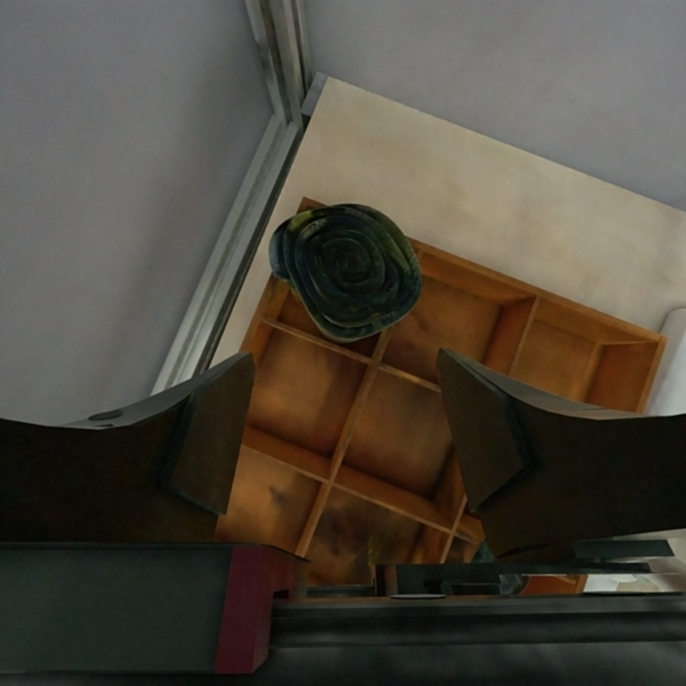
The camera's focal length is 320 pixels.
<question>Camera distance of the dark green cloth roll at pixel column 341, row 272?
(A) 4.3 in (B) 13.0 in (C) 7.5 in</question>
<answer>C</answer>
<question>Which is nearer to us in this shot, the surface at column 343, row 312 or the surface at column 194, row 514?
(A) the surface at column 343, row 312 (B) the surface at column 194, row 514</question>
<answer>B</answer>
<question>Depth-wise, which is further back, the surface at column 56, row 9 or the surface at column 312, row 565?
(A) the surface at column 56, row 9 (B) the surface at column 312, row 565</question>
<answer>B</answer>
<question>For the surface at column 142, row 76 and the surface at column 325, row 365, whose distance to the camera is larger?
(A) the surface at column 142, row 76 (B) the surface at column 325, row 365</question>
<answer>B</answer>
<question>In three-dimensional space, how far apart are the surface at column 45, row 306 and the dark green cloth roll at pixel column 341, row 272?
(A) 6.4 in (B) 2.0 in (C) 3.6 in (D) 1.1 in</question>
<answer>A</answer>
<question>What is the depth value of the surface at column 45, row 306?
(A) 6.8 in (B) 14.8 in</question>
<answer>A</answer>
<question>How far off is the surface at column 343, row 312 from the surface at column 56, row 9?
(A) 6.9 in (B) 12.2 in (C) 21.7 in</question>
<answer>A</answer>
